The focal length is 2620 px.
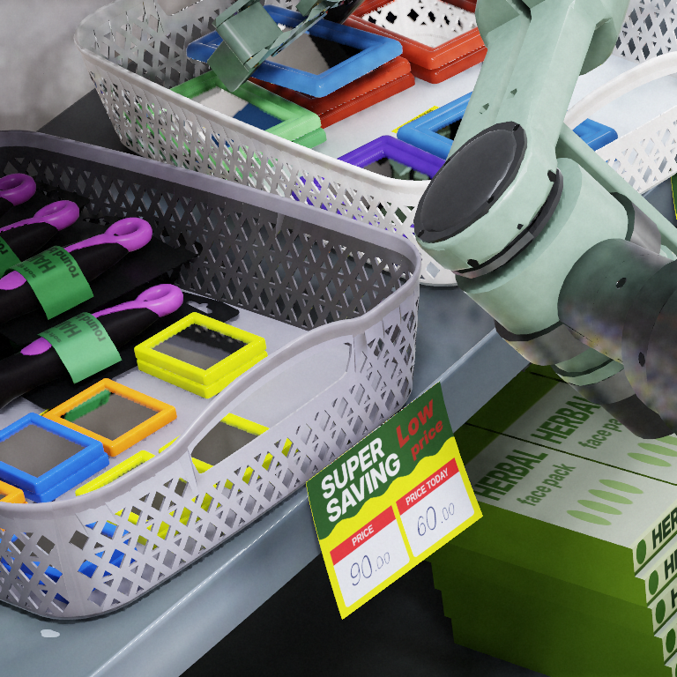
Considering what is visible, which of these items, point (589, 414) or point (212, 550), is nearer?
point (212, 550)

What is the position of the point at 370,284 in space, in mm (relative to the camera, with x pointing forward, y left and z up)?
(1247, -15, 26)

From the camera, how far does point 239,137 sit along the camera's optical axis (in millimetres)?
1362

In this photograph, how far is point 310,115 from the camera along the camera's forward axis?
1458mm

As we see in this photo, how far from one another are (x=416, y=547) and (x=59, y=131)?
436mm

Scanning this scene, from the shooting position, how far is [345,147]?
1.46 m

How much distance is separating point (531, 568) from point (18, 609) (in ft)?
1.79

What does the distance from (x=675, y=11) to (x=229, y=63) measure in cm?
24.8

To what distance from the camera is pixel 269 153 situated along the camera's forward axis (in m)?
1.35

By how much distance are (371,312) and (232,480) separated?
0.331ft

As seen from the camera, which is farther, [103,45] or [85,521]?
[103,45]

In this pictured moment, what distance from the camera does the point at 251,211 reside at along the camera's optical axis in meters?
1.29

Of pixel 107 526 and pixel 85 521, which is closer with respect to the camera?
pixel 85 521

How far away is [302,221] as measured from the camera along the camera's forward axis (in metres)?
1.27

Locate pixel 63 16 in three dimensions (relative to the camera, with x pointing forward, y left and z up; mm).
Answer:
(1565, 164, 192)

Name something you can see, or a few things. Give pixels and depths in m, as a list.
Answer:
- grey basket (327,373): 1.256 m
- packet (455,611): 1.673 m
- small blue mirror (38,462): 1.203 m

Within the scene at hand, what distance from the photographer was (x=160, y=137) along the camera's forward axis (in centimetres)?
144.4

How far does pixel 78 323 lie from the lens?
4.207ft
